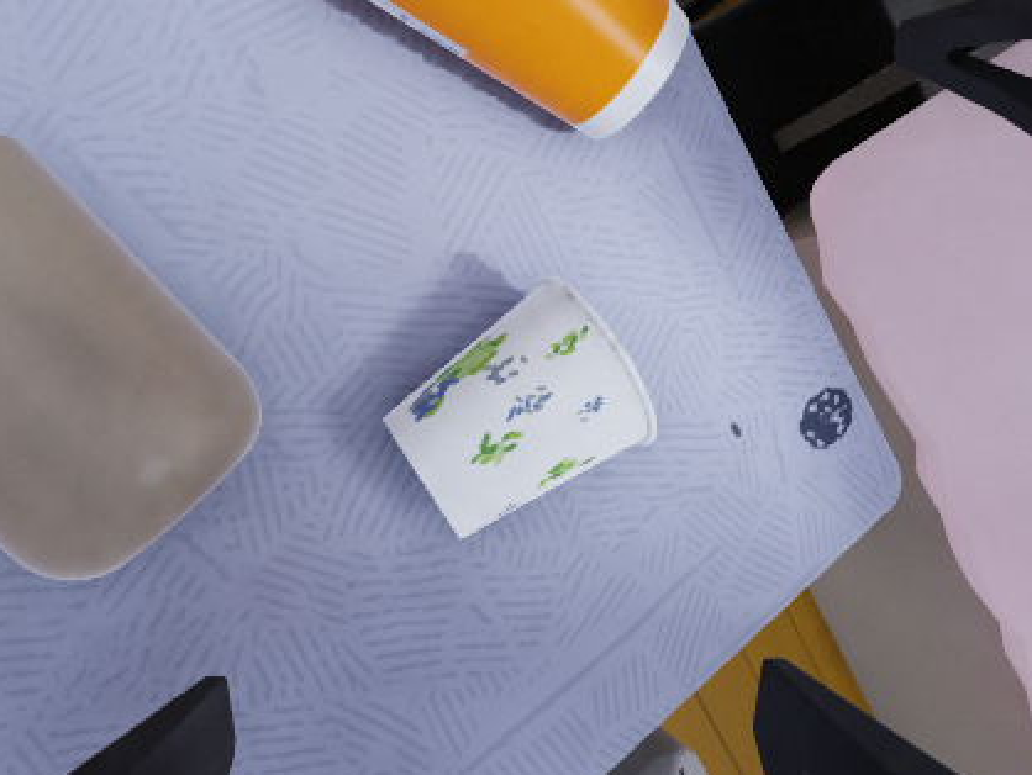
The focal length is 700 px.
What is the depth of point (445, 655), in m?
0.276
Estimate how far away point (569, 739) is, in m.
0.294
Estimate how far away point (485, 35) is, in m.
0.245
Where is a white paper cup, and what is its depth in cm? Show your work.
Pixel: (460, 438)
Endpoints: (417, 476), (619, 343)
Size in pixels = sqrt((619 - 417)^2 + (476 - 343)^2) = 242 px
Actual size ≈ 7.9 cm
Depth = focal length * actual size / size in pixels = 700 * 7.9 / 242 = 22.9 cm
